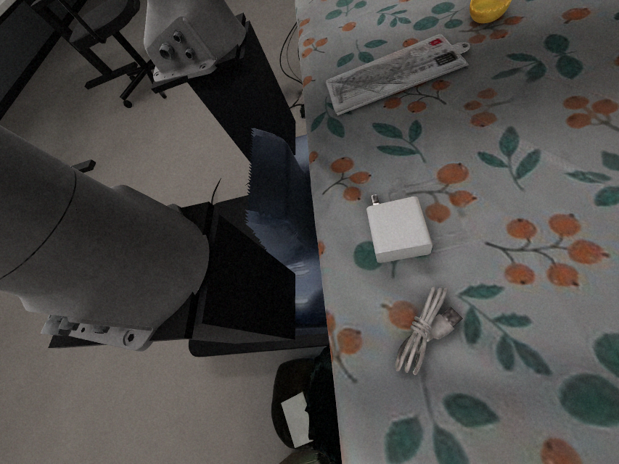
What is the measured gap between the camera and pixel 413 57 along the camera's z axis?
0.347 metres

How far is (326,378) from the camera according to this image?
0.644 meters

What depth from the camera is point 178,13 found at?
454 mm

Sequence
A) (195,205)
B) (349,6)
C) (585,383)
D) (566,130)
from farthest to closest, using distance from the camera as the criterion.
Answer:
(349,6) > (195,205) > (566,130) > (585,383)

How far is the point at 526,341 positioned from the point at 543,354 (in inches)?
0.47

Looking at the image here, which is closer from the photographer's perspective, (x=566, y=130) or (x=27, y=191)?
(x=27, y=191)

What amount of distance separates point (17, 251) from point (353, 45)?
18.67 inches

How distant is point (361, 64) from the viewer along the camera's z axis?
1.268ft

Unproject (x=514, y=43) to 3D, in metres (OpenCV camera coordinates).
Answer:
(0.255, -0.233, 0.311)

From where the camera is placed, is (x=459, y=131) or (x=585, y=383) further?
(x=459, y=131)

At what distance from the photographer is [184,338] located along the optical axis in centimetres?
27.4

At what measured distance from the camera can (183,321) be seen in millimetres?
282

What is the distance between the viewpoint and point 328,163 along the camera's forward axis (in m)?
0.320

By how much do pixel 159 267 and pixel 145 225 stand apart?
44 millimetres

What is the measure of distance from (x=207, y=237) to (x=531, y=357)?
0.341 meters

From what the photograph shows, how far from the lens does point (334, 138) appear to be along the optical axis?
0.337m

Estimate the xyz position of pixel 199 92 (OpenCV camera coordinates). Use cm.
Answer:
(-24.0, -30.9, 57.9)
